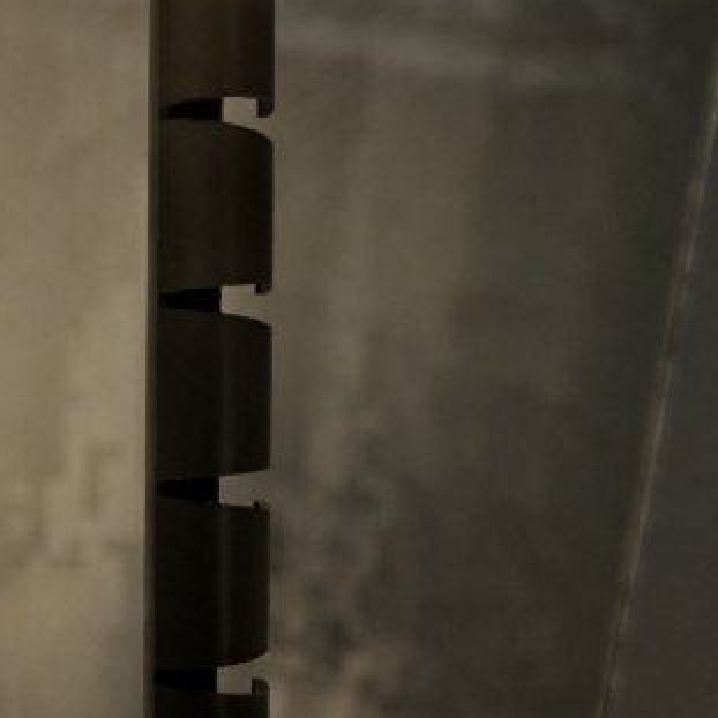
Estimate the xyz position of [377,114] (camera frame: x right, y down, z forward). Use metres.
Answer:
(0.003, -0.051, 0.257)

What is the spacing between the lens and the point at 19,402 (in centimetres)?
24.5

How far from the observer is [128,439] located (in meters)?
0.248

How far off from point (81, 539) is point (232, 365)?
0.160 m

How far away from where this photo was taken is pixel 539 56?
0.262 meters

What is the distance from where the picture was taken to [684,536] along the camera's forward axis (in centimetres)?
23.9

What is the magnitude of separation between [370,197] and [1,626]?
0.386 ft

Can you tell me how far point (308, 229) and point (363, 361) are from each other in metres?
0.030

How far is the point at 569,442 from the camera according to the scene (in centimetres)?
25.9

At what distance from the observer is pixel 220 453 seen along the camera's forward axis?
9.7 centimetres

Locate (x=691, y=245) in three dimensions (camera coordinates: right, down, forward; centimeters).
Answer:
(6.8, -2.3, 26.3)

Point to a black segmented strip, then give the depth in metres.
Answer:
[215,361], 0.097 metres

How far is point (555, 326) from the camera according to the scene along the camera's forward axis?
10.23 inches

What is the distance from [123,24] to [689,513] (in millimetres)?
150

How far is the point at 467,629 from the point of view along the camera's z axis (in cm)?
25.5
